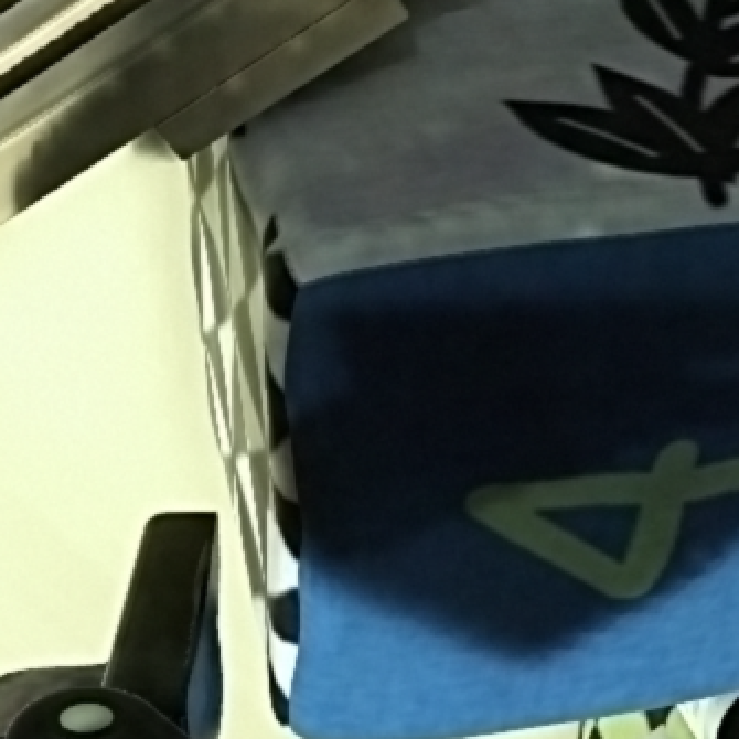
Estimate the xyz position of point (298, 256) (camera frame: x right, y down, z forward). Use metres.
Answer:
(-0.007, -0.011, 0.158)

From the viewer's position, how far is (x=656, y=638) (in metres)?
0.20

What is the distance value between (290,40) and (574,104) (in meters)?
0.03

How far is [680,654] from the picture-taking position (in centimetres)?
20.1

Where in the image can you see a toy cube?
(625,268)

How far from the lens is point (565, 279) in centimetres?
15.9

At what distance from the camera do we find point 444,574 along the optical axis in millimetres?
185

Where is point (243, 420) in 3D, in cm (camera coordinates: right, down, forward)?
(-1.6, 0.6, 19.9)

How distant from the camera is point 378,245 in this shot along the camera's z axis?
156 mm

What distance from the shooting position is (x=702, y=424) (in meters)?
0.17

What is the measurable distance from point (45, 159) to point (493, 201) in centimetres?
5.0

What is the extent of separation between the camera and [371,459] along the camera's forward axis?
170 mm

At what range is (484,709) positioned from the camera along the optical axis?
7.88 inches

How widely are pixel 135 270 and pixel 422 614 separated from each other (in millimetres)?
82
